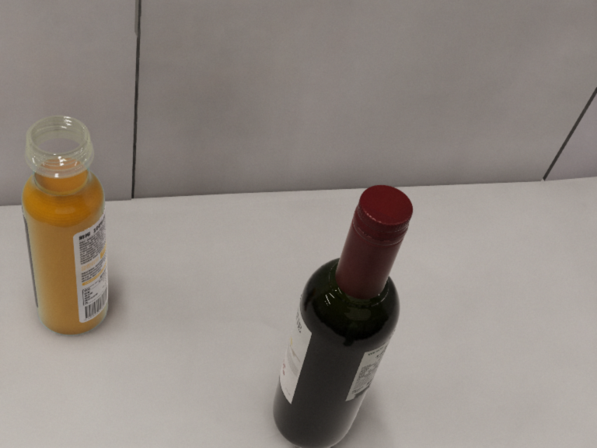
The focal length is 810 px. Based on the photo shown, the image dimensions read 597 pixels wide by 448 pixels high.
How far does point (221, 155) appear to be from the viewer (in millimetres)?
697

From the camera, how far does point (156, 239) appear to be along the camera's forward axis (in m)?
0.69

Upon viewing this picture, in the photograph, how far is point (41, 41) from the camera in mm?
570

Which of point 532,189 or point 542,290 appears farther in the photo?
point 532,189

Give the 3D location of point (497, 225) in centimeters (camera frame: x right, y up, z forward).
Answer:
(18.7, -0.1, 76.6)

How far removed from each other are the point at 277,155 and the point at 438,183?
17.3 cm

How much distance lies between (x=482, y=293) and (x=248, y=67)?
281mm

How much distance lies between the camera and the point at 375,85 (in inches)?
26.34

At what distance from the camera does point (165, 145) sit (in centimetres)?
67.6

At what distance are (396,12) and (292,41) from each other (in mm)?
81

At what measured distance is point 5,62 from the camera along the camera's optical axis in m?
0.58

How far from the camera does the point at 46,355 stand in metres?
0.60

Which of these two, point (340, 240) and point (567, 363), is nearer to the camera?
point (567, 363)

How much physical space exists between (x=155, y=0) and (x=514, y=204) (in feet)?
1.32

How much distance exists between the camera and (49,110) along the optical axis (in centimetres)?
61.8

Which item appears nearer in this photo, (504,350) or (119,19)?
(119,19)

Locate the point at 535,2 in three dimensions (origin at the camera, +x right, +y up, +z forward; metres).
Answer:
(0.184, 0.172, 0.633)
